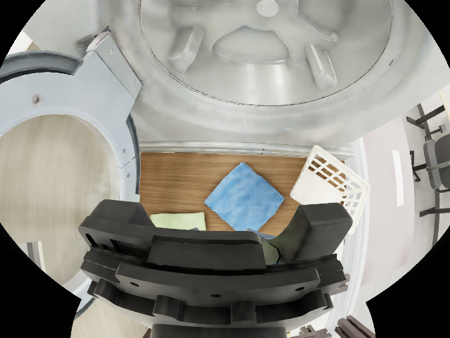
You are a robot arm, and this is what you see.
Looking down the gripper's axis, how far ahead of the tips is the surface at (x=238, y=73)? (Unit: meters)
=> 0.162
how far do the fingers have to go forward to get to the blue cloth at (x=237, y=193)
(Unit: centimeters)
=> 12.7
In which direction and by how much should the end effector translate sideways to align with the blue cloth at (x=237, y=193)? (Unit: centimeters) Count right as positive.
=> 2.3
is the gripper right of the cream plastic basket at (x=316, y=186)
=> no
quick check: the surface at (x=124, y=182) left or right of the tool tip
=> left
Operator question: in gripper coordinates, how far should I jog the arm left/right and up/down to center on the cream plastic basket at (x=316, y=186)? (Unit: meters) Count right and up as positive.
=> (0.183, -0.044)
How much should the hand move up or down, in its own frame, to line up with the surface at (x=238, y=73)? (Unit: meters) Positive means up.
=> 0.146
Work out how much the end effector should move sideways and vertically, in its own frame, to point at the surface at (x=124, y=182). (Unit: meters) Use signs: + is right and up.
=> (-0.110, 0.038)
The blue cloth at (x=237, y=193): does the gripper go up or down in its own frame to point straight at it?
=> down
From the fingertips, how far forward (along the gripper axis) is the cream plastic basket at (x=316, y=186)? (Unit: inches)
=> 5.5
